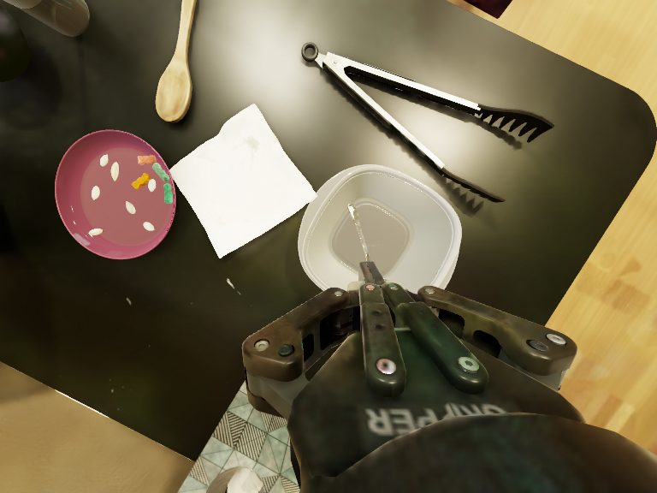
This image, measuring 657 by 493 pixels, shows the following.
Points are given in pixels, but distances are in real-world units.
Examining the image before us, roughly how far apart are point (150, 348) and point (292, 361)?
1.410ft

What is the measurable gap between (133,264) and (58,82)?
29.3 cm

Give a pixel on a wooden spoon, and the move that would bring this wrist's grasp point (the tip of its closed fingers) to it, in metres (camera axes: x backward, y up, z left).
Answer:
(180, 89), offset (-0.155, 0.245, 0.240)

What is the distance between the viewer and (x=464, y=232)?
329 millimetres

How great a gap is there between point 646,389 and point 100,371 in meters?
1.968

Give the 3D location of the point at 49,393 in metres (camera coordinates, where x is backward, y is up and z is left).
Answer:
(-0.390, -0.251, 0.479)

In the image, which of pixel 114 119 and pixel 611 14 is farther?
pixel 611 14

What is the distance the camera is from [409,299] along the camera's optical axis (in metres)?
0.112

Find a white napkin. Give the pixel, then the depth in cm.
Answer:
(250, 187), 33.9 cm

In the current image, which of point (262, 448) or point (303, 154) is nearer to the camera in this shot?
point (262, 448)

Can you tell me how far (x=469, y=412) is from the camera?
0.204 feet

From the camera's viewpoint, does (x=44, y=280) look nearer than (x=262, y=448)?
No

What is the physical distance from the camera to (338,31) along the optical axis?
313 mm

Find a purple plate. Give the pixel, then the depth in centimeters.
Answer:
[72,203], 35.1 centimeters

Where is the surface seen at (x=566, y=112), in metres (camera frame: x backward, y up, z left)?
(-0.306, 0.180, -0.320)

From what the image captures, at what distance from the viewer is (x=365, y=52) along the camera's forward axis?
314 millimetres

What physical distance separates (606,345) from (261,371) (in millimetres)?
1617

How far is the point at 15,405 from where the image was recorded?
1.173 feet

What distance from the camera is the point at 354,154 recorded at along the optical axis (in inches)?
12.89

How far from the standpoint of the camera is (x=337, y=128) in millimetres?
326
